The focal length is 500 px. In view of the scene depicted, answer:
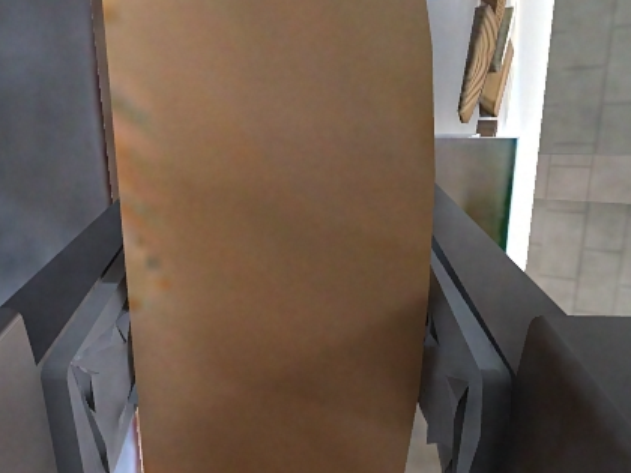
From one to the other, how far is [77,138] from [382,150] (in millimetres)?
106

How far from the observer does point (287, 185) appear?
1.70 inches

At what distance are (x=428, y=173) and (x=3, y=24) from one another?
0.107 m

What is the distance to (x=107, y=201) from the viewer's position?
13.4 centimetres

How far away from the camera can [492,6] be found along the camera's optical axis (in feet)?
1.790

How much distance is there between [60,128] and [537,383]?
121mm

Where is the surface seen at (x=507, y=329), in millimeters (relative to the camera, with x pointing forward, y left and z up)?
(40, -14, -7)

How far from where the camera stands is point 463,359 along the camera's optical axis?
39 mm

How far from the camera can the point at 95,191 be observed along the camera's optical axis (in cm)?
13.0

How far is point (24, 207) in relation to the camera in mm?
112

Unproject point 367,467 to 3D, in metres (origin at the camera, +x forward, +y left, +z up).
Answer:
(0.050, -0.005, -0.023)

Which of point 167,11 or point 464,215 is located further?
point 464,215

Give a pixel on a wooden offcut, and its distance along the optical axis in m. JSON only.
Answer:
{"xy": [478, 35], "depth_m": 0.523}

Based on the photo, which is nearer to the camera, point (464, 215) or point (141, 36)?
point (141, 36)

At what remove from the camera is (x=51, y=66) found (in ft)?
0.377

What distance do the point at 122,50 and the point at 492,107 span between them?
625 millimetres

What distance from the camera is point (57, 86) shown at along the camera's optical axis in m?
0.117
